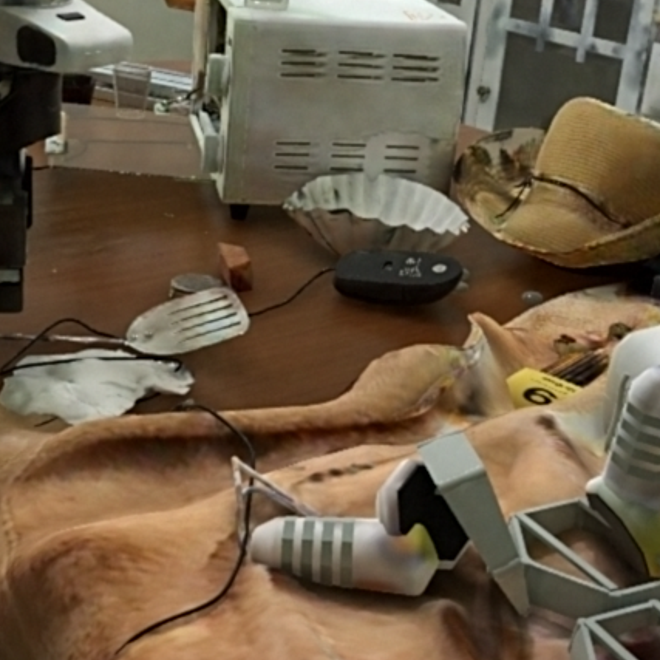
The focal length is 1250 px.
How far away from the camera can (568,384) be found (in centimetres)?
88.7

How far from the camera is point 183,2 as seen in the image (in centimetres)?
158.2

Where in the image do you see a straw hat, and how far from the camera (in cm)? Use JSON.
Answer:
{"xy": [581, 203], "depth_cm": 113.7}

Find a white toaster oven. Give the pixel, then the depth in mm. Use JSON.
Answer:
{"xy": [252, 82], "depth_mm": 1154}

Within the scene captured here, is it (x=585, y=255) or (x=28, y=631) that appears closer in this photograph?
(x=28, y=631)

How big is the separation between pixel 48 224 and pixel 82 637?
0.626 metres

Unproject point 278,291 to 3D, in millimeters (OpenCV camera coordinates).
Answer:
(-43, -33, 1054)

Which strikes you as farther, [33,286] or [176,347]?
[33,286]

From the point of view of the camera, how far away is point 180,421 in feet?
2.390

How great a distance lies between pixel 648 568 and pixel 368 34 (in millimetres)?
649

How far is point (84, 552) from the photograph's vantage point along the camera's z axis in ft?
2.042

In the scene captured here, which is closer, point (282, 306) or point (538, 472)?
point (538, 472)

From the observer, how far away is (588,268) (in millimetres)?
1162

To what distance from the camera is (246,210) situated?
47.99 inches

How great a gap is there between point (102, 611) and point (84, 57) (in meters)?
0.344

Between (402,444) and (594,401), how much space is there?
0.154 meters

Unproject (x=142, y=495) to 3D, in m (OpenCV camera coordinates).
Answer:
(-0.105, 0.093, 0.704)

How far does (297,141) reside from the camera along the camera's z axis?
1.182m

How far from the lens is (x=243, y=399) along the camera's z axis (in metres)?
0.855
